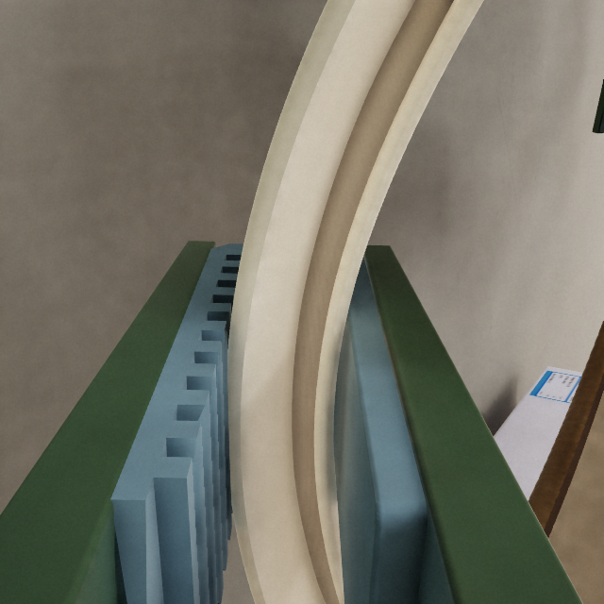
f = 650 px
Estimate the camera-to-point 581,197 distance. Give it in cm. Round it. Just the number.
89

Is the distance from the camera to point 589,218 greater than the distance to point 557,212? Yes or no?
yes

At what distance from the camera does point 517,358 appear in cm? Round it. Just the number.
75

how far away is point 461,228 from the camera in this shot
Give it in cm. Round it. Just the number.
55

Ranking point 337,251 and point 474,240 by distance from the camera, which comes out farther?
point 474,240

